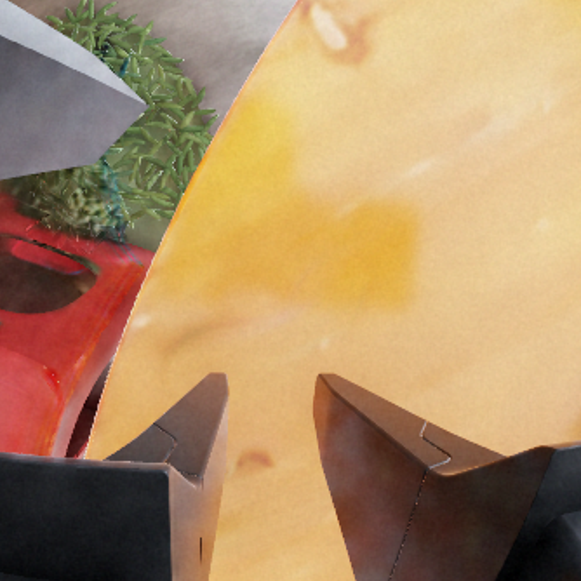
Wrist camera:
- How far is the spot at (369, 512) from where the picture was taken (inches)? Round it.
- 3 in
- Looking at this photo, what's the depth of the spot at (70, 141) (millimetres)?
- 551 mm
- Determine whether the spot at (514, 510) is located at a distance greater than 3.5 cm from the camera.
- Yes
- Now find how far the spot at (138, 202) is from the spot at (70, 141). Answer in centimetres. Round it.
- 29 cm
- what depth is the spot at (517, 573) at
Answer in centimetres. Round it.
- 5 cm
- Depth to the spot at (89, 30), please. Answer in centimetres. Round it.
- 74 cm
